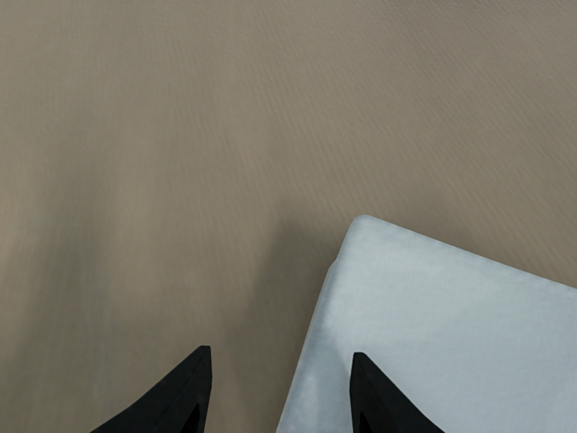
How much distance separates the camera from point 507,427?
0.10 metres

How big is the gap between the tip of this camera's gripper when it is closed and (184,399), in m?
0.03

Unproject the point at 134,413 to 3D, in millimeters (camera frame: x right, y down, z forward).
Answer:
(-28, 36, 66)

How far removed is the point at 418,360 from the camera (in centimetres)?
11.4

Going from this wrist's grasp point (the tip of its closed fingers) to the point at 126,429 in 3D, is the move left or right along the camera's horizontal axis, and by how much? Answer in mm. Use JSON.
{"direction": "left", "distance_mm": 25}

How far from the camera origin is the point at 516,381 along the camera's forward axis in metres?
0.11

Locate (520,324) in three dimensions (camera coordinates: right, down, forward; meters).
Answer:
(0.074, 0.035, 0.117)

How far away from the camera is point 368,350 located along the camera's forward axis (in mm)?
115

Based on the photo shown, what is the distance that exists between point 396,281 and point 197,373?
7.1cm

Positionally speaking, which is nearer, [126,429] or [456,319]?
[126,429]

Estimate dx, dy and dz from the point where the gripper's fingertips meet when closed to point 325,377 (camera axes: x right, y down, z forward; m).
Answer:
(0.013, 0.006, 0.006)

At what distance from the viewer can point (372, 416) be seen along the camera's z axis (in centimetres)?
8.0

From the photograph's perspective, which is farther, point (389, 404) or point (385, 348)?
point (385, 348)

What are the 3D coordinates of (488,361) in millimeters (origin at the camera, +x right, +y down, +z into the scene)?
(62, 45, 113)

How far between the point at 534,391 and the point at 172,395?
103mm

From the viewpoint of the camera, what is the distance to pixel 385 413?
71mm

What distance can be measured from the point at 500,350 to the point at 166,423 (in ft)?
0.33

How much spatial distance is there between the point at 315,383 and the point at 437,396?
1.44 inches

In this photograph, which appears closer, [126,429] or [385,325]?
[126,429]

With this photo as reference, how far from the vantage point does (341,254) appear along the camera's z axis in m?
0.13

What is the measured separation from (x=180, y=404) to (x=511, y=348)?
100mm

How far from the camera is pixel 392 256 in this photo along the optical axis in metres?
0.13

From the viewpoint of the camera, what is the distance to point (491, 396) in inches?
4.27

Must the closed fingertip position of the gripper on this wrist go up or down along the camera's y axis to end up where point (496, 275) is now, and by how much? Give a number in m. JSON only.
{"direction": "up", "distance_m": 0.023}
